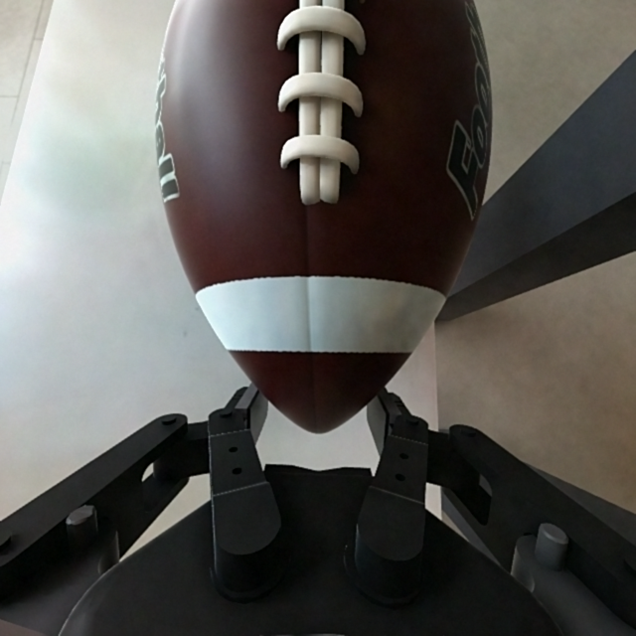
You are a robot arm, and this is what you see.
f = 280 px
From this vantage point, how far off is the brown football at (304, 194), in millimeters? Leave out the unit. 73
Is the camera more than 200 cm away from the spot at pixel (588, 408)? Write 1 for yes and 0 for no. 0
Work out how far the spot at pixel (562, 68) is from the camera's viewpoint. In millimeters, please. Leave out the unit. 1156
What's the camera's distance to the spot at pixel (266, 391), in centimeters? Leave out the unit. 11.2
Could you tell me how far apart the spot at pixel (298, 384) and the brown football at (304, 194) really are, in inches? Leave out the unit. 2.5
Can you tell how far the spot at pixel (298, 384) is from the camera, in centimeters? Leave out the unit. 10.1
